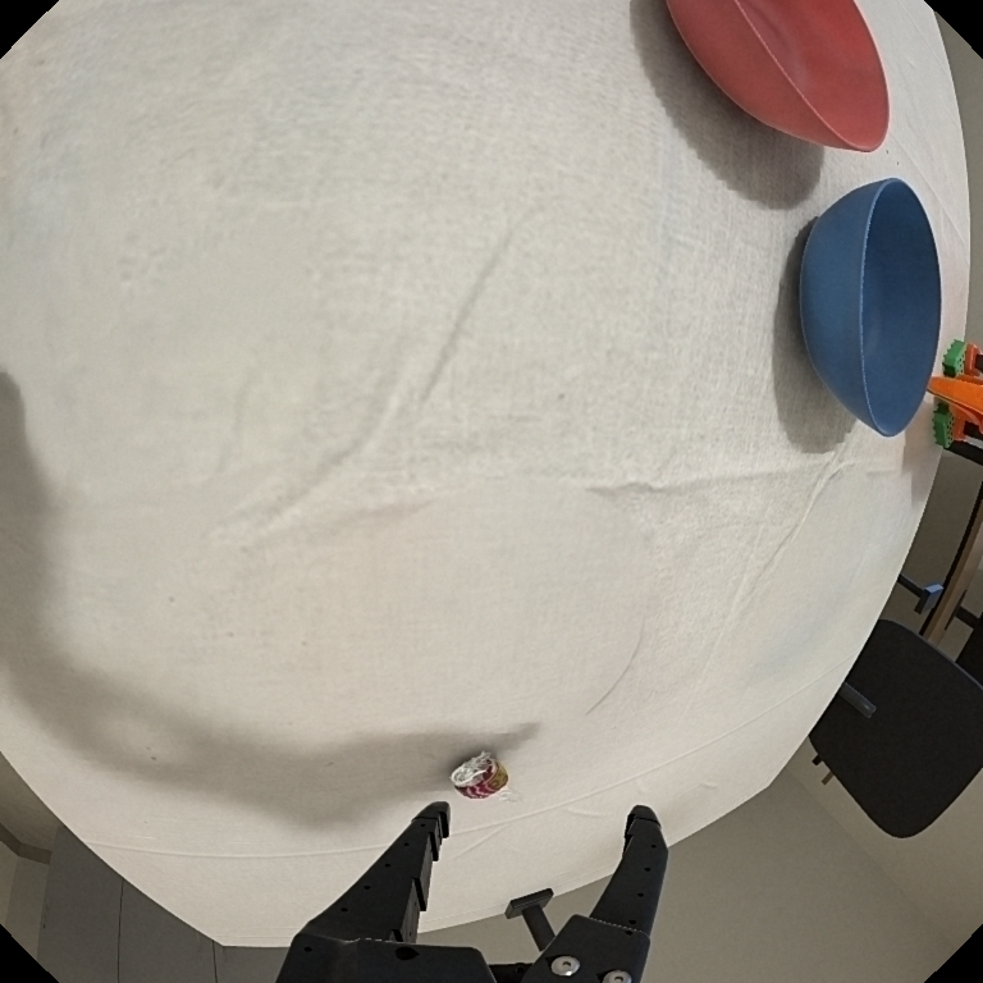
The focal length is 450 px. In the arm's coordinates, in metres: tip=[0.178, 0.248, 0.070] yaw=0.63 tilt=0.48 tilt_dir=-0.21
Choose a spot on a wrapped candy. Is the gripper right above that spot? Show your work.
Wrapped candy: at (480, 777)
Spot straight below the gripper: (441, 683)
Error right in the picture ≈ 0.009 m
Error up in the picture ≈ -0.047 m
Picture right, in the arm's axes = (cos(yaw), sin(yaw)) = (cos(0.63), sin(0.63)) = (0.808, 0.589)
Picture up, in the arm's axes = (-sin(yaw), cos(yaw)) = (-0.589, 0.808)
Move = error right × picture right + error up × picture up = 0.009 × (0.808, 0.589) + (-0.047) × (-0.589, 0.808) = (0.035, -0.033) m
New position = tip + move = (0.178, 0.248) + (0.035, -0.033) = (0.213, 0.215) m
Length of the move = √(0.035² + (-0.033)²) = 0.048 m
Lined up (within 0.02 m)? 0.048 ≥ 0.02, so no
